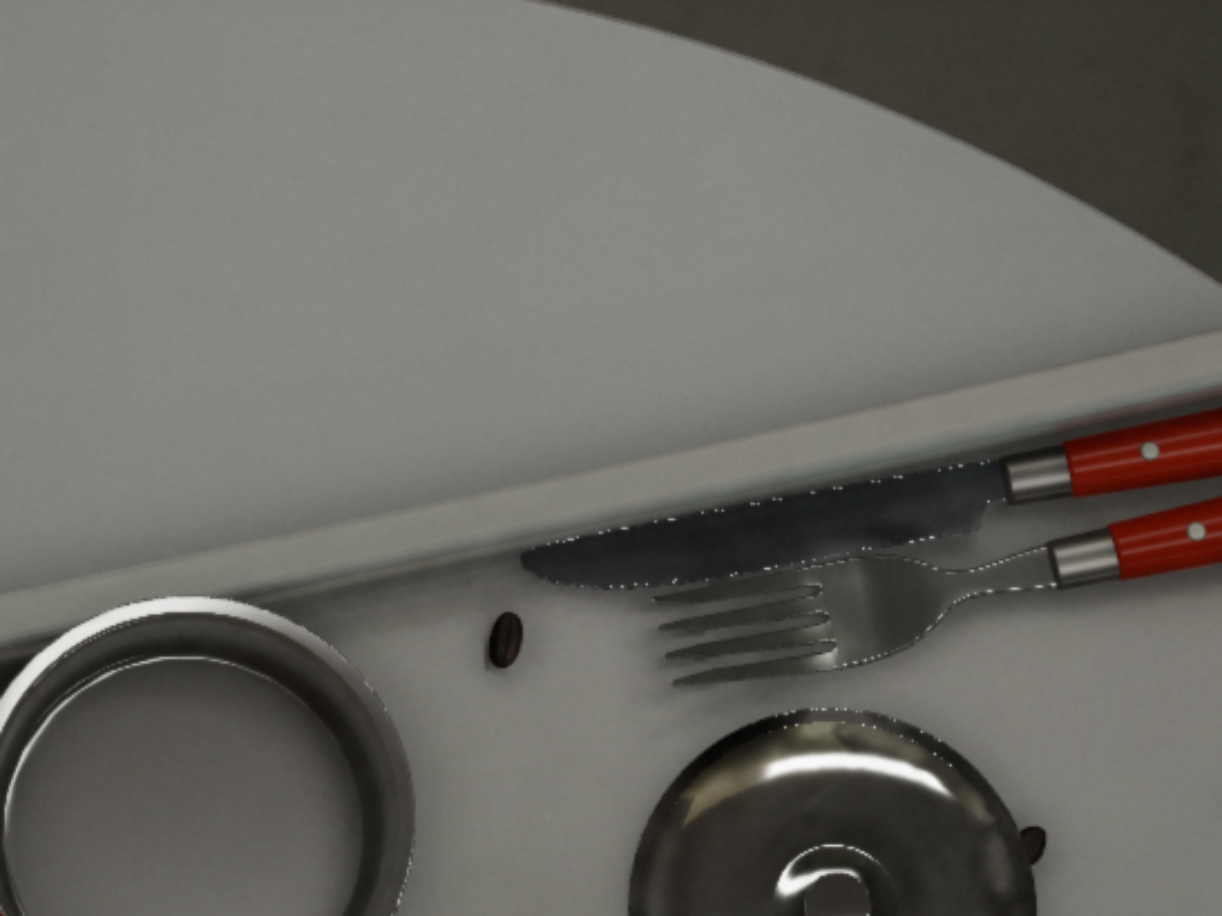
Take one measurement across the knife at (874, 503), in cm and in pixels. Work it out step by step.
Real size: about 1.6 cm
Endpoints: (870, 480), (883, 546)
Size in pixels = sqrt((883 - 870)^2 + (546 - 480)^2) = 67 px
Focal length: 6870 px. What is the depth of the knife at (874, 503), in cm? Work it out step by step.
Depth = focal length * real size / size in pixels = 6870 * 1.6 / 67 = 164.1 cm
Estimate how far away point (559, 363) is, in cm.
158.7
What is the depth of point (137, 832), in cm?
155.3
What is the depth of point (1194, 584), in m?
1.58
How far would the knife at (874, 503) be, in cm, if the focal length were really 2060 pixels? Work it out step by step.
Depth = focal length * real size / size in pixels = 2060 * 1.6 / 67 = 49.2 cm
